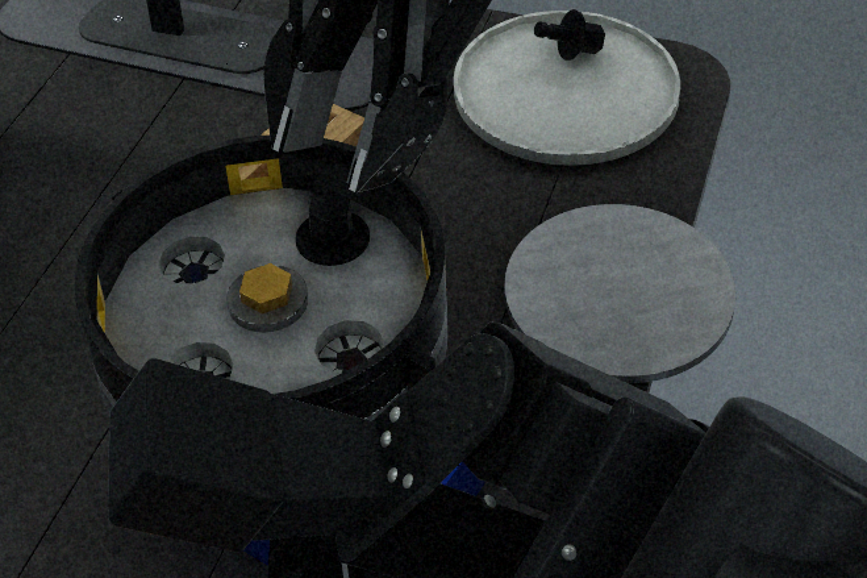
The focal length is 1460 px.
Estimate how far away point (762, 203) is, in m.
1.808
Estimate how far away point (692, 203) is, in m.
0.843
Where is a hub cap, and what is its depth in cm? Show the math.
Position in the image: (540, 95)
Endpoints: (453, 88), (679, 88)
Span in the image = 679 − 453 = 226 px
Actual span ≈ 14.2 cm
Distance = focal length × actual span / span in the image = 1460 × 14.2 / 226 = 91.7 cm
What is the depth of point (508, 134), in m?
0.885
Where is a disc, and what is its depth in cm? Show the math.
Position in the image: (655, 310)
Endpoints: (522, 240), (726, 335)
Span in the image = √((726 − 522)² + (335 − 240)²) = 225 px
Actual span ≈ 12.4 cm
Distance = focal length × actual span / span in the image = 1460 × 12.4 / 225 = 80.5 cm
